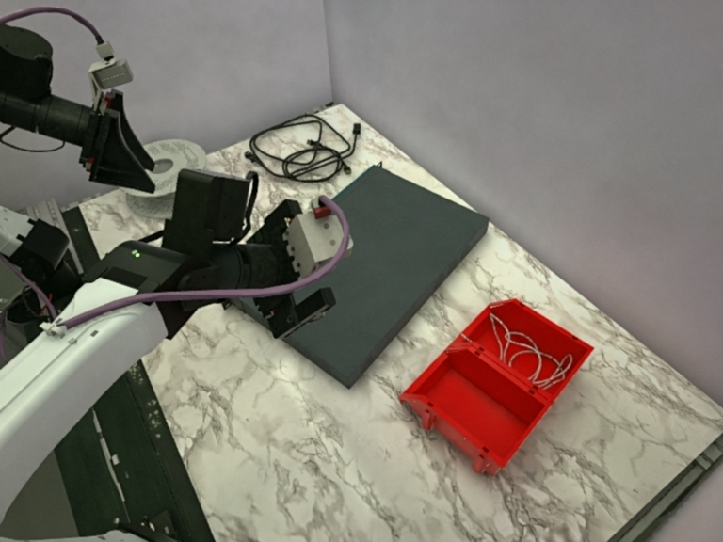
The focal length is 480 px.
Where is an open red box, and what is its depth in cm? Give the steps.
Position in the image: (496, 411)
Edges: (446, 438), (548, 319)
Size in the image = √((548 - 446)² + (438 - 319)²) = 157 px
Physical size ≈ 24.3 cm
Distance = focal length · physical size / size in the image = 480 · 24.3 / 157 = 74.3 cm
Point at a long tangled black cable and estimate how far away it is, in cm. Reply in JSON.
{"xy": [356, 125], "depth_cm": 124.3}
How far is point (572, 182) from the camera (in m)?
0.783
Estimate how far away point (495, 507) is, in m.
0.663
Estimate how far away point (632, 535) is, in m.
0.652
